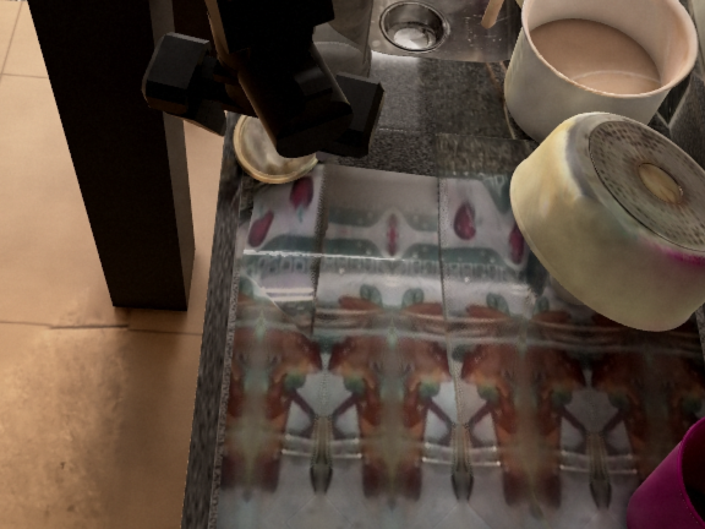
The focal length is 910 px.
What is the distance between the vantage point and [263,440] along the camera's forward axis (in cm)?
74.9

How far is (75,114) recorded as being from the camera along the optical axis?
4.001 ft

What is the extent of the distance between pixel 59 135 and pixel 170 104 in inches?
50.58

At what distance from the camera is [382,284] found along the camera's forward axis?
32.78 inches

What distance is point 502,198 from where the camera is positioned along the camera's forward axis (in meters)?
0.875

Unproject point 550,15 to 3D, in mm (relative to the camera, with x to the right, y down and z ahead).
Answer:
(204, -257, 946)

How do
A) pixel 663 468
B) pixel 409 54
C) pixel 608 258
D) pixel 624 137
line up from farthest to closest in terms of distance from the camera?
pixel 409 54
pixel 624 137
pixel 608 258
pixel 663 468

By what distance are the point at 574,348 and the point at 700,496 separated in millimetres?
159

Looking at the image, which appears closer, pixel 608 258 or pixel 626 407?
pixel 608 258

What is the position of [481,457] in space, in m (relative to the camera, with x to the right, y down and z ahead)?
(0.107, 0.160, 0.762)

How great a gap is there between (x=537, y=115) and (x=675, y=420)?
0.314m

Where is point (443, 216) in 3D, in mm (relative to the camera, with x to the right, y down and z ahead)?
(86, -46, 867)

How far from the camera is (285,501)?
72.7cm

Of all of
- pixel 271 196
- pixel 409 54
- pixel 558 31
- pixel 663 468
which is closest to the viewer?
pixel 663 468

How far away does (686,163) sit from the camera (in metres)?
0.810

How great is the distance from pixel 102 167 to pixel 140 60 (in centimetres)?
24.9

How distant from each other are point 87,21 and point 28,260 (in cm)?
80.0

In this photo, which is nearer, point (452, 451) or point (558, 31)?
point (452, 451)

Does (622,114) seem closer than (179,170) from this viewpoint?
Yes

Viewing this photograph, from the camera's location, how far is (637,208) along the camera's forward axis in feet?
2.378

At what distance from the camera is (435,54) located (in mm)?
1215

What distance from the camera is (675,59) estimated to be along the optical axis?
0.900m

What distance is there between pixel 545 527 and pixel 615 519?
0.194 feet
